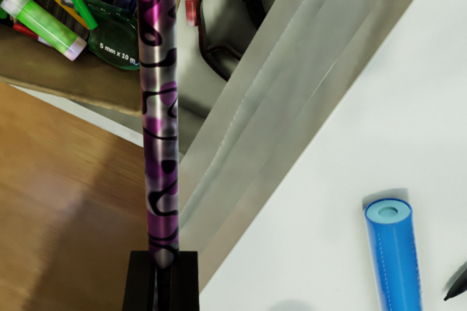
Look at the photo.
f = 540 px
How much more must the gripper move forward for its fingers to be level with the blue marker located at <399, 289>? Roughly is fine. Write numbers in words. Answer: Seven centimetres.
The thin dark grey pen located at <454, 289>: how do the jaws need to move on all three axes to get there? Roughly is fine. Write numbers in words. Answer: Right: thirteen centimetres, down: eight centimetres, forward: eight centimetres.
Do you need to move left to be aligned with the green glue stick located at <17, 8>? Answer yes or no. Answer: Yes.
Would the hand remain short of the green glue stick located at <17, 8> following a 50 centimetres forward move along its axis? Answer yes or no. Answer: No.
